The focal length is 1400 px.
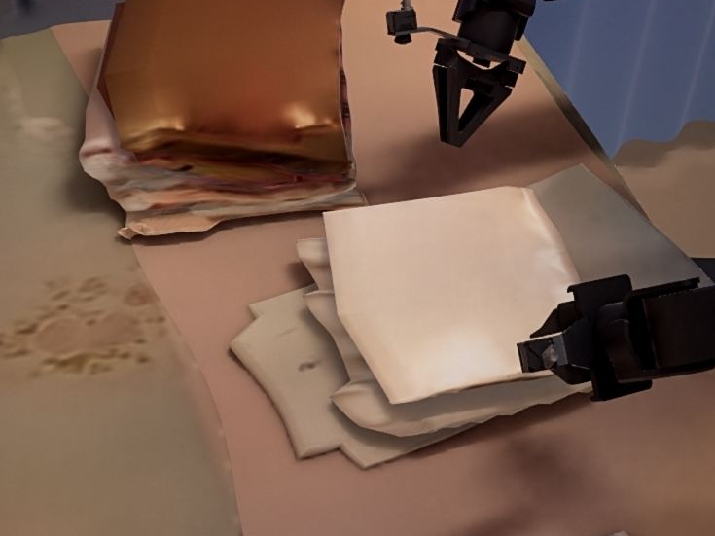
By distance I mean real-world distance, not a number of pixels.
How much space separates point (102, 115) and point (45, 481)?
1.468 feet

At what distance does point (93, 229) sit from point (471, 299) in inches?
16.86

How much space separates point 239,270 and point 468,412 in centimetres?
31.1

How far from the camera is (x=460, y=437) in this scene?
1351 mm

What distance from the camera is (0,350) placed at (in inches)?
55.16

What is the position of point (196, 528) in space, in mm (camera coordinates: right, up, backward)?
(-146, -235, -1267)

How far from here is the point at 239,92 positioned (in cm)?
153.0

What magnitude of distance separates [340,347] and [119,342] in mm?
225

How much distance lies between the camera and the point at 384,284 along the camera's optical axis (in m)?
1.378

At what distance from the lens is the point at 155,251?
150.2 centimetres

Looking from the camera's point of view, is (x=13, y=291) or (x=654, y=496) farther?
(x=13, y=291)

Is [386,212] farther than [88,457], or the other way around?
[386,212]

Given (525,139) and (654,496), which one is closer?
(654,496)

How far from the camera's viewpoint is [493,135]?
165.4 cm

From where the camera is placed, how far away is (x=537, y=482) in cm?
131.6

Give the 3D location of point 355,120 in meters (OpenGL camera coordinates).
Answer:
(-0.002, 0.176, -1.667)

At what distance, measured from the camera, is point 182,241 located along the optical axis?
4.965 feet
